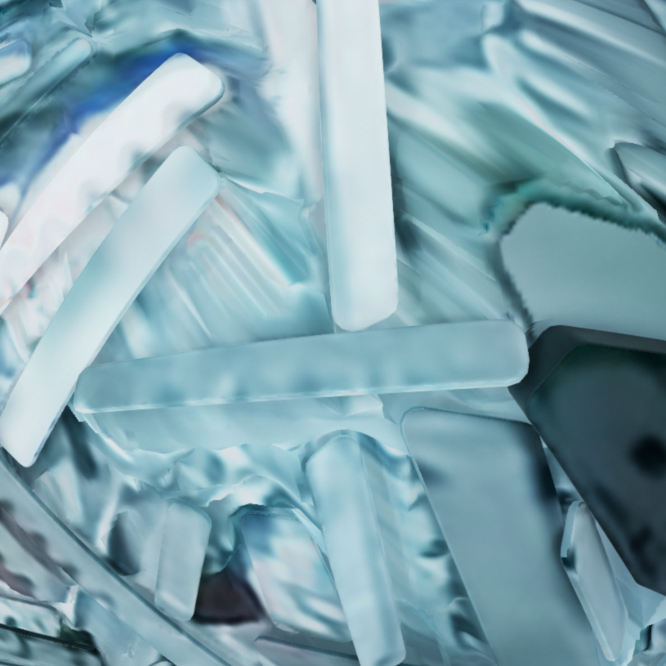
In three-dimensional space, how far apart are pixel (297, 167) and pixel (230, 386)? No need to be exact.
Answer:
3 centimetres
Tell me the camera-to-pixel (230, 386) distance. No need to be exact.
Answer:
7 centimetres
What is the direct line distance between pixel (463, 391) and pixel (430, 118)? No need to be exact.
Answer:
5 centimetres
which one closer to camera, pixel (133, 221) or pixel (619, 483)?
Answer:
pixel (619, 483)
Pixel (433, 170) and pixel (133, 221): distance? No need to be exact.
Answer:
5 centimetres
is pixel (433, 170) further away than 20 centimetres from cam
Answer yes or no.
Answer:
no
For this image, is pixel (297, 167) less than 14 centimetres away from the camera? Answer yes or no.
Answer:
yes
